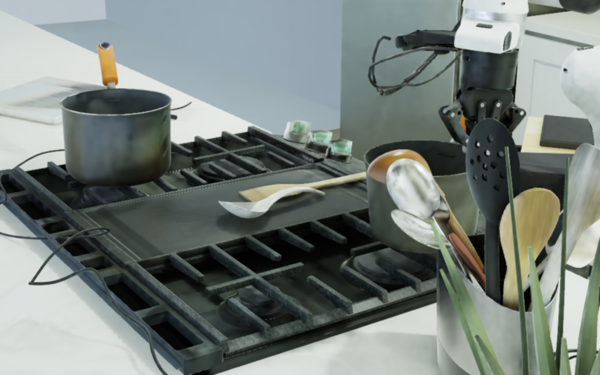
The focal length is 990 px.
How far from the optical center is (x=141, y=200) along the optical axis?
1.609 meters

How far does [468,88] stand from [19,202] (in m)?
0.758

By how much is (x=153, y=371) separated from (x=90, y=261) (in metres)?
0.290

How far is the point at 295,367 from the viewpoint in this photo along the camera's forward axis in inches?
46.01

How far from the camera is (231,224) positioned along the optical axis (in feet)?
4.980

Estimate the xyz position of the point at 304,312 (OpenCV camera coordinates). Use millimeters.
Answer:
(5, 154, 1232)

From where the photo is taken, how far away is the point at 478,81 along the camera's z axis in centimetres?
133.7

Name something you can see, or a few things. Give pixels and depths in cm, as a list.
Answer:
- black slotted spoon (493, 206): 93.9 cm
- black stovetop grate (279, 144): 190.6 cm
- large dark pot (137, 139): 162.2 cm
- potted plant (544, 339): 55.6 cm

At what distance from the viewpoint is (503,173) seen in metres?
2.023

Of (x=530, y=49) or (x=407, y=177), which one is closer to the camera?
(x=407, y=177)

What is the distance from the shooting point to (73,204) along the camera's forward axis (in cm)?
171.0

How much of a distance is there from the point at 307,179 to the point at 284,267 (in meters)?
0.383

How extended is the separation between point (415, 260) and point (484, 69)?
0.939ft

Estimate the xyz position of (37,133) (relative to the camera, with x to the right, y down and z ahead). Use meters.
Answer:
(-0.541, -0.112, 2.050)

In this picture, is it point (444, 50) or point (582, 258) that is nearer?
point (582, 258)

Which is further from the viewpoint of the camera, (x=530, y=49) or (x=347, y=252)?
(x=530, y=49)

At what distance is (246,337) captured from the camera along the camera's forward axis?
1.188 meters

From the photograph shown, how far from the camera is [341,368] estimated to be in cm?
116.7
